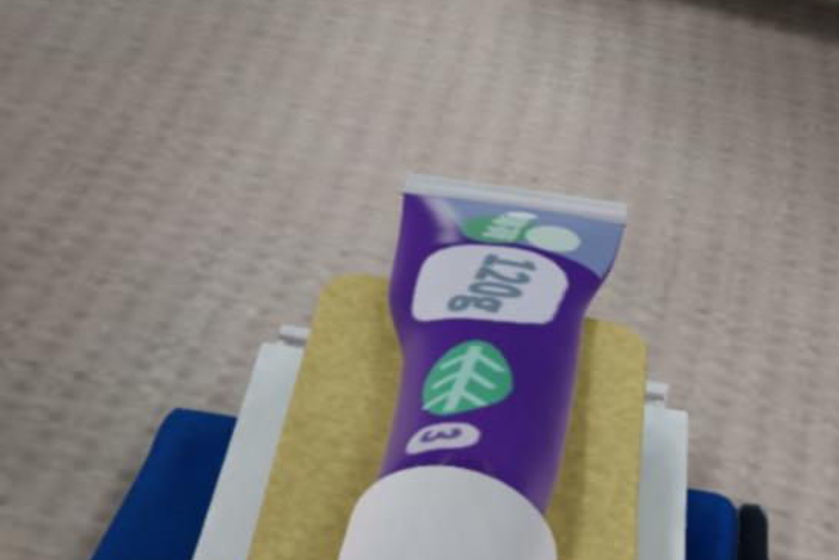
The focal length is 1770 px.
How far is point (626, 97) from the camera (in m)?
0.588
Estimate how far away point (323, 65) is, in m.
0.578
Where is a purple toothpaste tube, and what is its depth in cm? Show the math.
Position in the image: (469, 373)
Opposite edges: (396, 333), (578, 359)
Size in the image = sqrt((578 - 396)^2 + (359 - 333)^2) = 184 px
True size ≈ 3.6 cm
Depth = focal length * true size / size in the image = 1770 * 3.6 / 184 = 34.6 cm
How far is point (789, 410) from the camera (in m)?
0.477
